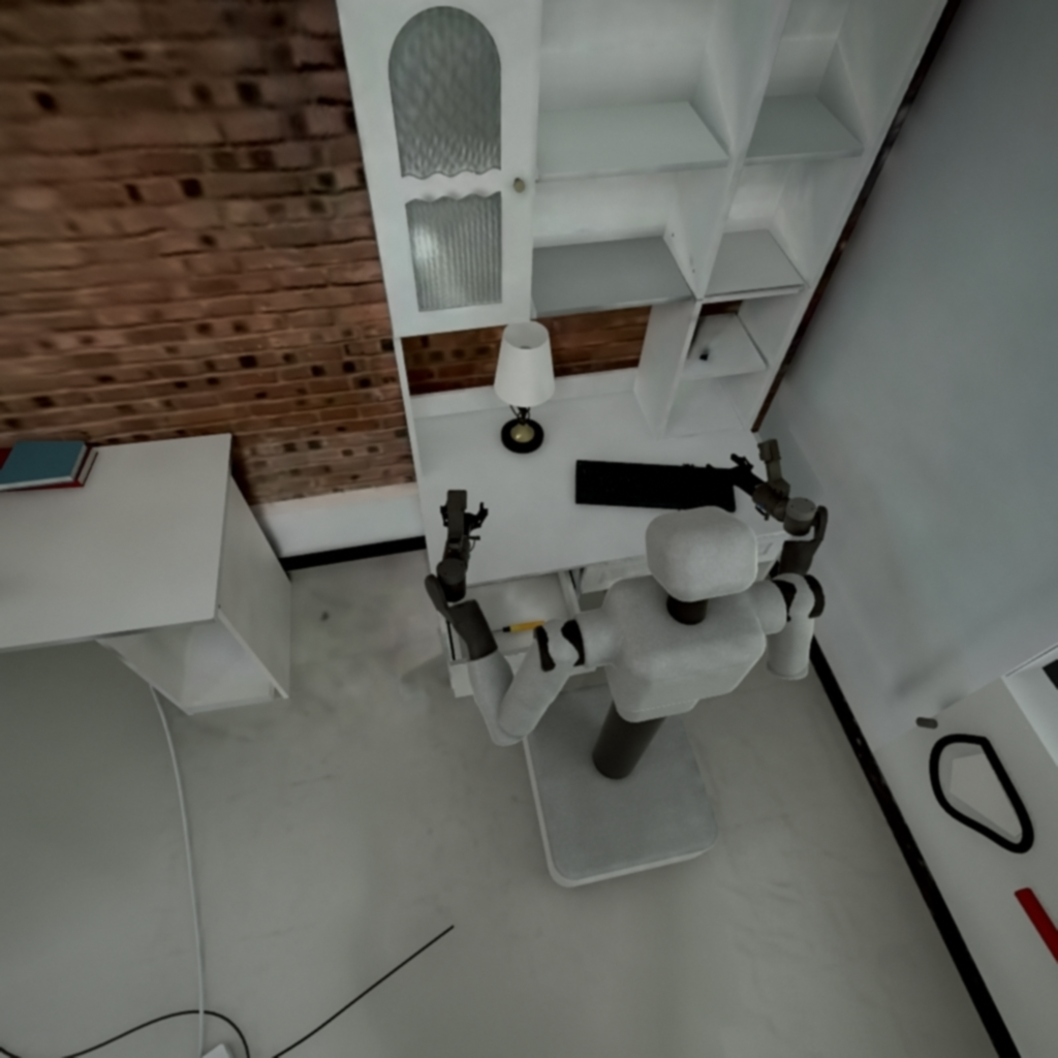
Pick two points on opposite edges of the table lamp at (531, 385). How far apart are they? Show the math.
Physical size ≈ 16.0 cm
Opposite edges: (495, 390), (554, 383)
Size in the image = √((554 - 495)² + (390 - 383)²) = 59 px
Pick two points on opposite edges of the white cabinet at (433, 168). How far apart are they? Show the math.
Physical size ≈ 30.1 cm
Opposite edges: (365, 168), (536, 168)
Size in the image = 536 - 365 = 171 px
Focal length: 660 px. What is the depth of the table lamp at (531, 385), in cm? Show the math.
Distance from the camera = focal length × physical size / size in the image = 660 × 16.0 / 59 = 179.0 cm
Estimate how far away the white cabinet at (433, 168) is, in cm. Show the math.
Distance from the camera = focal length × physical size / size in the image = 660 × 30.1 / 171 = 116.2 cm
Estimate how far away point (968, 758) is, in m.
1.72
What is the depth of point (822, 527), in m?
1.44
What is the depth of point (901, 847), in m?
2.05
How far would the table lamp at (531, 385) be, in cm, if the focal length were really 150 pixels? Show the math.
Distance from the camera = focal length × physical size / size in the image = 150 × 16.0 / 59 = 40.7 cm
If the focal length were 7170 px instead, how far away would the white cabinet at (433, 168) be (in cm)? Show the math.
Distance from the camera = focal length × physical size / size in the image = 7170 × 30.1 / 171 = 1262.1 cm
